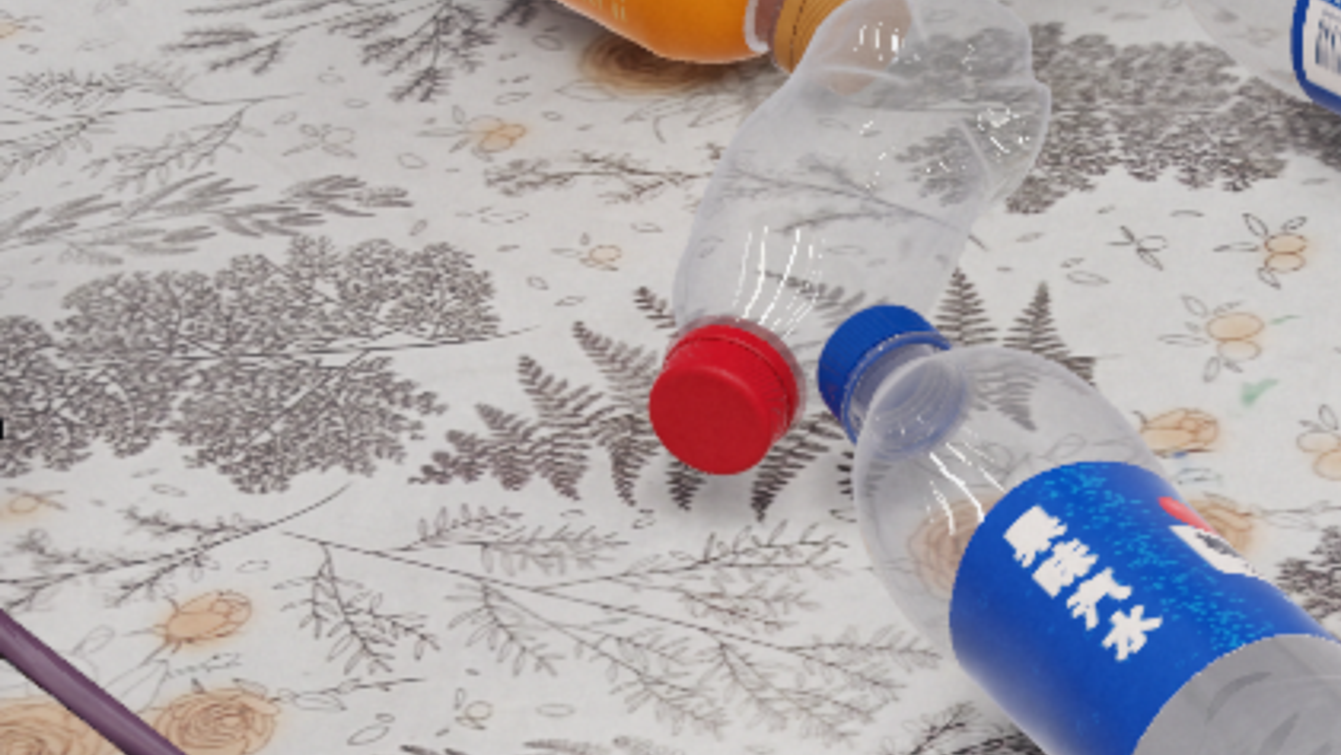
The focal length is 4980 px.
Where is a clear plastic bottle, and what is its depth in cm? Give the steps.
Pixel: (775, 253)
Edge pixels: (743, 121), (955, 271)
Apparent span = √((955 − 743)² + (271 − 121)²) = 260 px
True span ≈ 6.0 cm
Distance from the camera = focal length × true span / apparent span = 4980 × 6.0 / 260 = 114.9 cm
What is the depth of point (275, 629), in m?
1.090
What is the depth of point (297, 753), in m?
1.053
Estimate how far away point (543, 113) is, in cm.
126.3
